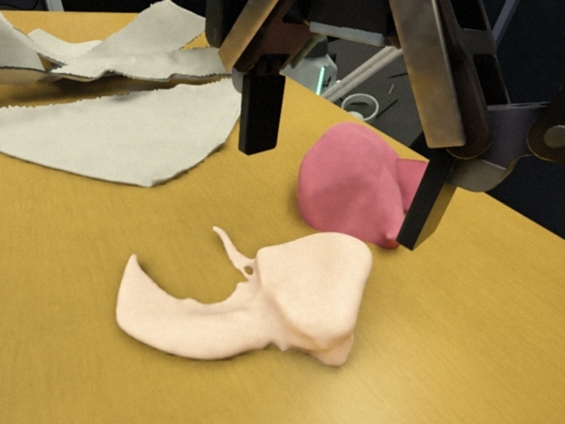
Where along the depth axis is the jagged off-white sheet seen at (135, 140), counting from the camera?
approximately 40.1 cm
Need to know the nearer one: the spot at (129, 146) or the spot at (174, 389).
the spot at (174, 389)
For my depth test, please say which of the spot at (314, 88) and the spot at (315, 206) is the farther object.
the spot at (314, 88)
